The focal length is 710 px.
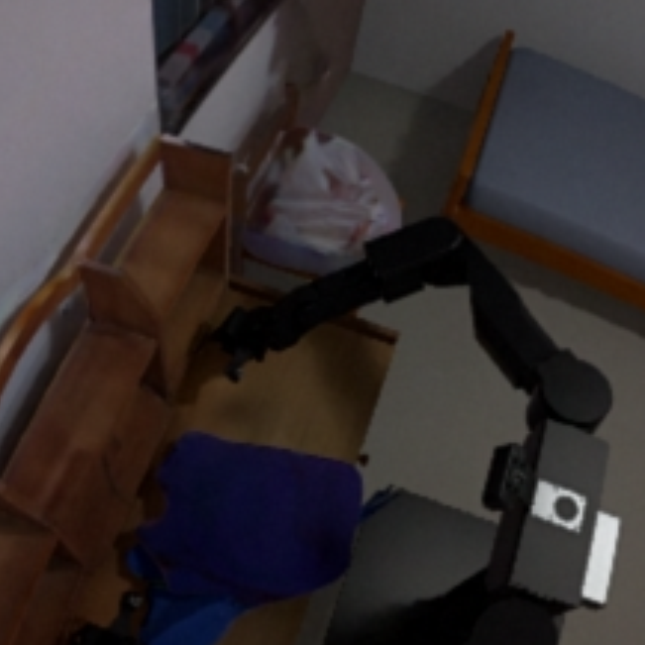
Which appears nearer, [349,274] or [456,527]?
[349,274]

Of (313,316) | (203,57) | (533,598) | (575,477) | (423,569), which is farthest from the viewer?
(423,569)

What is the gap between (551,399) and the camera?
1019 mm

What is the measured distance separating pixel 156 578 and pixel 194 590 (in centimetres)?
9.1

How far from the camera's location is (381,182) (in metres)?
1.965

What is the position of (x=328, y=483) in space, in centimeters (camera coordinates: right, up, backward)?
(1.0, -27.3, -118.0)

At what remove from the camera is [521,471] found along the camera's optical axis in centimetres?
89.6

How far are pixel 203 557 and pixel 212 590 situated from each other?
5.6 centimetres

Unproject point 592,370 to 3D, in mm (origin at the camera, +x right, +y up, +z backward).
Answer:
(421, -63, -1048)

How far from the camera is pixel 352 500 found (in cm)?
117.0

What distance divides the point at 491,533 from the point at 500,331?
34.62 inches

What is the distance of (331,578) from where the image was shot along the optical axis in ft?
3.566

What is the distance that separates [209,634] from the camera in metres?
1.049

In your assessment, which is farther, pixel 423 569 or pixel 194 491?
pixel 423 569

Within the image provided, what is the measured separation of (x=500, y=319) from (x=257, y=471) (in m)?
0.487

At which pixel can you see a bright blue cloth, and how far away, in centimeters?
(167, 634), 102.5 centimeters

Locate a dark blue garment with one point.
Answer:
(257, 545)

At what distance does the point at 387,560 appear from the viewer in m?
1.714

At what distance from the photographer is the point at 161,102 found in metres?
1.386
